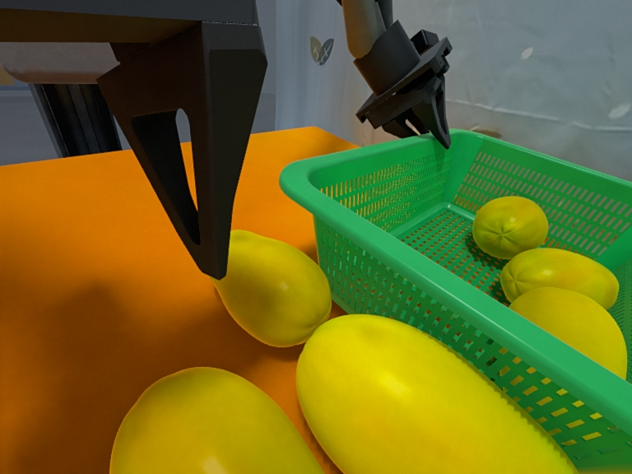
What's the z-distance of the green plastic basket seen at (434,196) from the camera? 15.1 inches
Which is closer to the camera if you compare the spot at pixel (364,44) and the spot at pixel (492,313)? the spot at pixel (492,313)
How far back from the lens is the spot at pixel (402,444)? 4.1 inches
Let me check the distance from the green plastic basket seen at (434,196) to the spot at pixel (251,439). 14.3 inches
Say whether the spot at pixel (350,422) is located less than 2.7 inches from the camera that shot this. nope
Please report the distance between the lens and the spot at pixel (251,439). 4.0 inches
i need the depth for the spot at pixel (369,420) 4.4 inches
